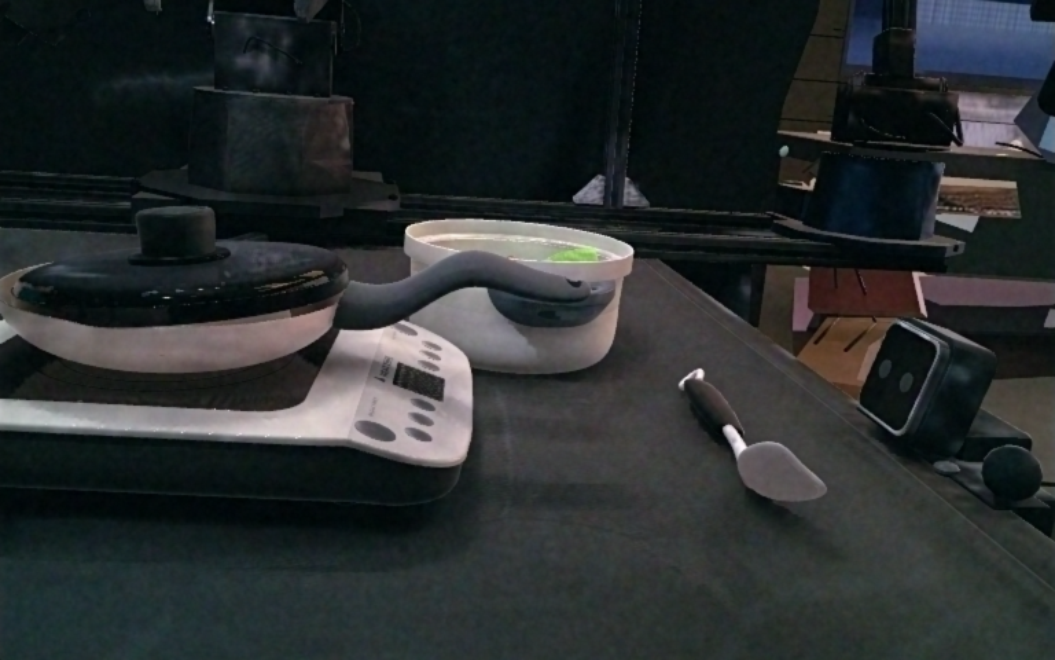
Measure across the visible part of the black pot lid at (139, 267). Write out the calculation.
Actual size ≈ 10.3 cm
Edge pixels: (22, 275), (337, 255)
Apparent size = √((337 − 22)² + (275 − 255)²) = 316 px
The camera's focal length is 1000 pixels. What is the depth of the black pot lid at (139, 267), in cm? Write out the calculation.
Depth = focal length × actual size / apparent size = 1000 × 10.3 / 316 = 32.6 cm
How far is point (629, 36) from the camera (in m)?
0.945
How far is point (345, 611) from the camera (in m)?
0.262
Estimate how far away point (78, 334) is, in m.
0.300
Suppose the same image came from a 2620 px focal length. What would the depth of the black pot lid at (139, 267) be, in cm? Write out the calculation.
Depth = focal length × actual size / apparent size = 2620 × 10.3 / 316 = 85.4 cm
